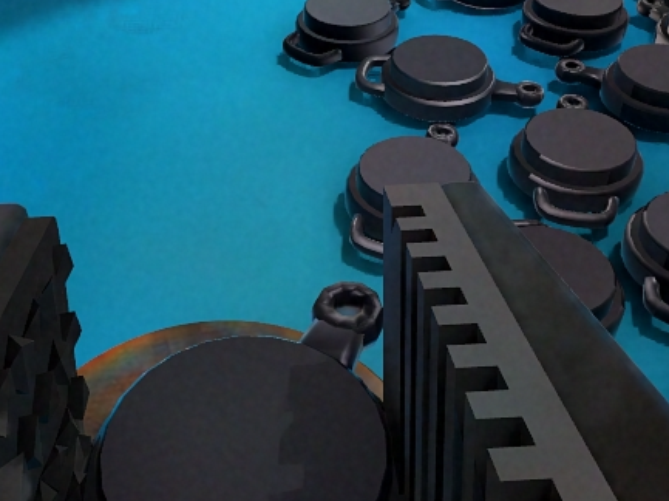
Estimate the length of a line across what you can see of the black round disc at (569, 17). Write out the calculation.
True span ≈ 2.5 cm
Edges: (521, 17), (628, 17)
Span in the image = 628 - 521 = 107 px
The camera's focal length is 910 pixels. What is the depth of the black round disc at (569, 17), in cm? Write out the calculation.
Depth = focal length · true span / span in the image = 910 · 2.5 / 107 = 21.3 cm
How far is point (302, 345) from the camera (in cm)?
7.1
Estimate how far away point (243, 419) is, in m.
0.07
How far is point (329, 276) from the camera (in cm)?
15.6
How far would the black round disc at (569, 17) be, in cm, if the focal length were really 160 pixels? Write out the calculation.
Depth = focal length · true span / span in the image = 160 · 2.5 / 107 = 3.7 cm
